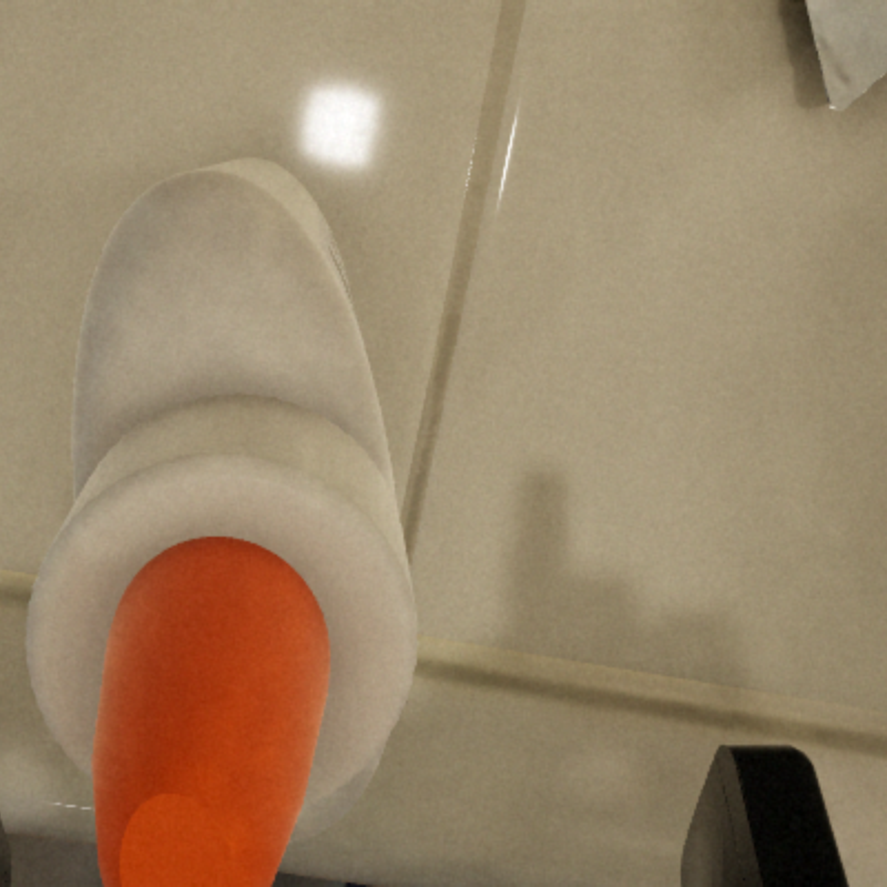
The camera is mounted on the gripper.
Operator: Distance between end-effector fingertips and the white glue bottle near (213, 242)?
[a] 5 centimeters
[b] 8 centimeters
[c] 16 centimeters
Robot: a
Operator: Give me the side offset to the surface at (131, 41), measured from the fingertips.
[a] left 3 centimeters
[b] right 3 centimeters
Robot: a
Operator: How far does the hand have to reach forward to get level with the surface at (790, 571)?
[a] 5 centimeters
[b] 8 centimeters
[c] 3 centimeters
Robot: b
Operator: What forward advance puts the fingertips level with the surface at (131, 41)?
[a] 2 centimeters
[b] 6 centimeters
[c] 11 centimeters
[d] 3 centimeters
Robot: c
